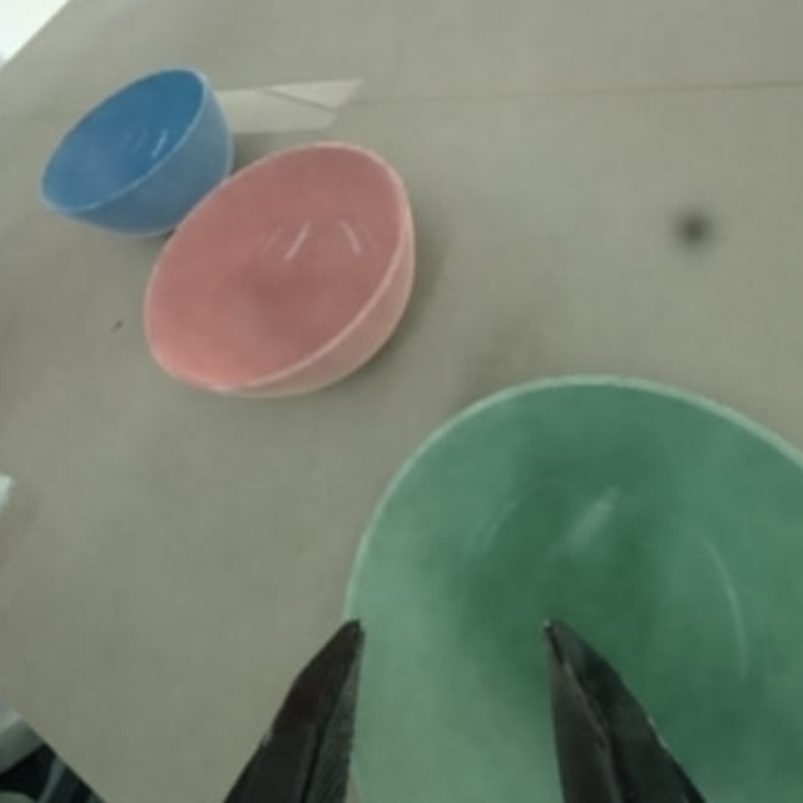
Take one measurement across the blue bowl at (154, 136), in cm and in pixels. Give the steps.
True span ≈ 11.7 cm
Edge pixels: (78, 222), (213, 93)
Apparent span = √((213 − 78)² + (222 − 93)²) = 187 px
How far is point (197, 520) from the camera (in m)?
0.205
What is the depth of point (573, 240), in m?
0.213
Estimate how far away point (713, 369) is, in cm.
16.9
